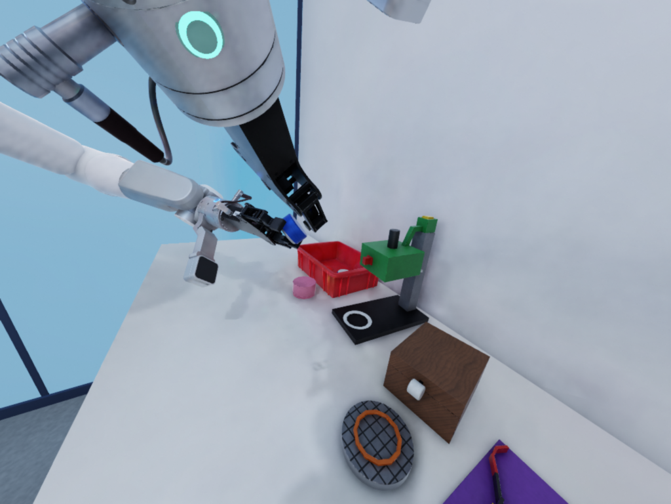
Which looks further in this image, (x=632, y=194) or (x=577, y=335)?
(x=577, y=335)

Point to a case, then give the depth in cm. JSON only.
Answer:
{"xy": [430, 380], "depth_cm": 26.1}

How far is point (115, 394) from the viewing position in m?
0.277

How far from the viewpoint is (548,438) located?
27.4cm

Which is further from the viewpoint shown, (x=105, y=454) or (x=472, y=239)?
(x=472, y=239)

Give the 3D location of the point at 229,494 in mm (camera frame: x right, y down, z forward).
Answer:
(-103, 233, 202)

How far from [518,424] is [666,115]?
406mm

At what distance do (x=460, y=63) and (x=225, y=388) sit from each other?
0.687 meters

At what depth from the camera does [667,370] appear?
245 mm

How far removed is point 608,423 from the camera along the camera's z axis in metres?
0.287

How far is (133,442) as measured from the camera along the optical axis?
232 millimetres

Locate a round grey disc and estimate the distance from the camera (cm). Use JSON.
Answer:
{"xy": [374, 456], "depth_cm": 23.0}

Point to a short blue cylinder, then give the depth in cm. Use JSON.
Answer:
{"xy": [295, 227], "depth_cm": 30.0}

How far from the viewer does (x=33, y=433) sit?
0.814 meters

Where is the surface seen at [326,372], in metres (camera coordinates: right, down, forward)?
(-0.014, 0.193, 0.337)

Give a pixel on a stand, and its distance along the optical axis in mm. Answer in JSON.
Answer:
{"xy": [394, 311], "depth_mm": 493}

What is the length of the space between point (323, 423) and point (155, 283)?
53.5 cm

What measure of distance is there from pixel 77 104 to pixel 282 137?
0.082 meters

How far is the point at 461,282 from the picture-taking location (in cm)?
43.9

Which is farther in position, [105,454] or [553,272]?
[553,272]

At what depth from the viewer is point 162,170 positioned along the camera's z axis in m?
0.415
